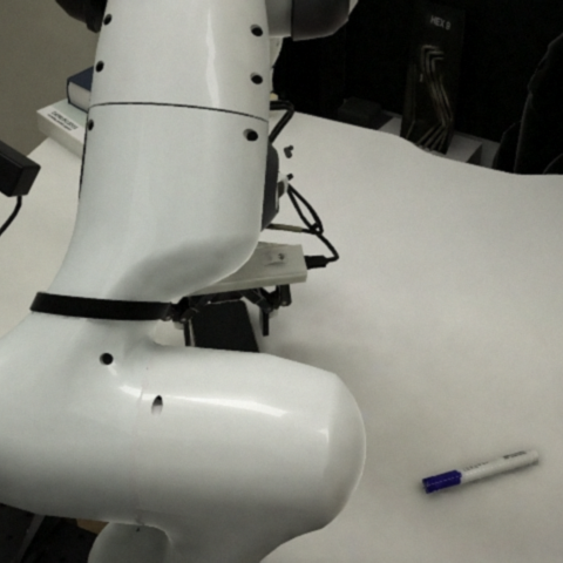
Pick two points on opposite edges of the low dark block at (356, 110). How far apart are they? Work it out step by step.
True size ~ 6.9 cm
Edges: (341, 106), (378, 117)
Size in the image = sqrt((378 - 341)**2 + (117 - 106)**2) = 39 px
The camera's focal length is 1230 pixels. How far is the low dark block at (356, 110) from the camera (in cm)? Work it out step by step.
Distance = focal length * true size / size in the image = 1230 * 6.9 / 39 = 217.6 cm
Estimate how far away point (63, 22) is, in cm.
252.0
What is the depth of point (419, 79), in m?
2.078
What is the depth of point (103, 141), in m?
0.713
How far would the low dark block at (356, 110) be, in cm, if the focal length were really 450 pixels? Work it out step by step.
Distance = focal length * true size / size in the image = 450 * 6.9 / 39 = 79.6 cm
